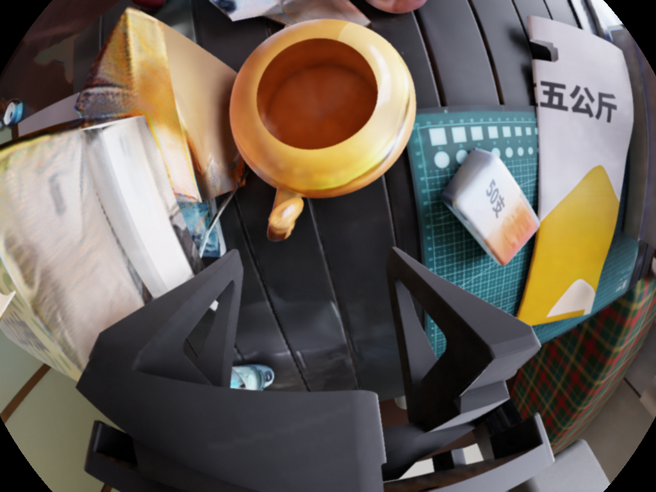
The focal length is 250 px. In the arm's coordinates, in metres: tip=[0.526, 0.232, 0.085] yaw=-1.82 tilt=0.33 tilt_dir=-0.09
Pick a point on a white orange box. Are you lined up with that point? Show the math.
White orange box: at (481, 198)
Going straight down, the gripper lands at: (320, 218)
Offset right in the image ≈ 0.113 m
Offset up in the image ≈ 0.026 m
Image right, in the arm's axes = (cos(yaw), sin(yaw)) = (cos(-1.82), sin(-1.82)) = (-0.247, -0.969)
Image up, in the arm's axes = (-sin(yaw), cos(yaw)) = (0.969, -0.247)
Move = offset right * image right + offset up * image up = 0.113 * (-0.247, -0.969) + 0.026 * (0.969, -0.247) = (-0.003, -0.116) m
Target = tip + move = (0.526, 0.232) + (-0.003, -0.116) = (0.523, 0.116) m
Length of the move = sqrt((-0.003)^2 + (-0.116)^2) = 0.116 m
Lined up (within 0.02 m)? 0.116 >= 0.02, so no
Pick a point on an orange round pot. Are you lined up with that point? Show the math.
Orange round pot: at (296, 125)
Going straight down, the gripper lands at: (320, 218)
Offset right in the image ≈ -0.016 m
Offset up in the image ≈ 0.070 m
Image right, in the arm's axes = (cos(yaw), sin(yaw)) = (cos(-1.82), sin(-1.82)) = (-0.247, -0.969)
Image up, in the arm's axes = (-sin(yaw), cos(yaw)) = (0.969, -0.247)
Move = offset right * image right + offset up * image up = -0.016 * (-0.247, -0.969) + 0.070 * (0.969, -0.247) = (0.072, -0.002) m
Target = tip + move = (0.526, 0.232) + (0.072, -0.002) = (0.598, 0.230) m
Length of the move = sqrt(0.072^2 + (-0.002)^2) = 0.072 m
Lined up (within 0.02 m)? 0.072 >= 0.02, so no
